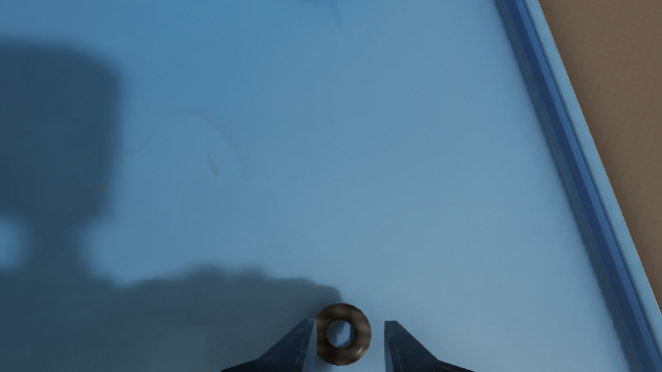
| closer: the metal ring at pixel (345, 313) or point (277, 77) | The metal ring at pixel (345, 313). |
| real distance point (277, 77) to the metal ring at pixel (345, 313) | 6.7 centimetres. |
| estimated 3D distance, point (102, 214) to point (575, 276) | 12.0 centimetres. |
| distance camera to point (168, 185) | 16.6 centimetres. |
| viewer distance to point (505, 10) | 17.5 centimetres. |
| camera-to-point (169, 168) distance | 16.7 centimetres. |
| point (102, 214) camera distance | 16.4 centimetres. |
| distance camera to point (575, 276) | 15.5 centimetres. |
